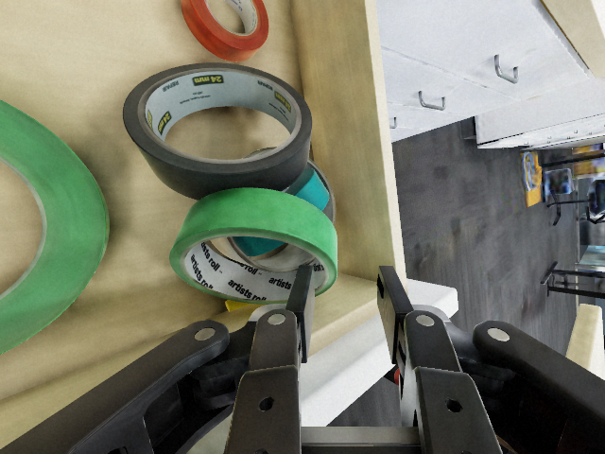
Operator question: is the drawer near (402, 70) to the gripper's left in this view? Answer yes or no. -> No.
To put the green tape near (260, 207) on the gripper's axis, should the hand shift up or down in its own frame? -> Up.
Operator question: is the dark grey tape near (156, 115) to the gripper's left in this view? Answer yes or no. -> Yes.
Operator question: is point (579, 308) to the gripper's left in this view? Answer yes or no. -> No.
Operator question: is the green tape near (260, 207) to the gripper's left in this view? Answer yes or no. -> Yes.
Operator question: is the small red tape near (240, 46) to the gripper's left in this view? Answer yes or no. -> Yes.
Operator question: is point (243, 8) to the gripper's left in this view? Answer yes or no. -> Yes.
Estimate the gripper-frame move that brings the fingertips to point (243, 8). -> Left by 2.8 inches, up by 6.4 inches and forward by 4.4 inches.
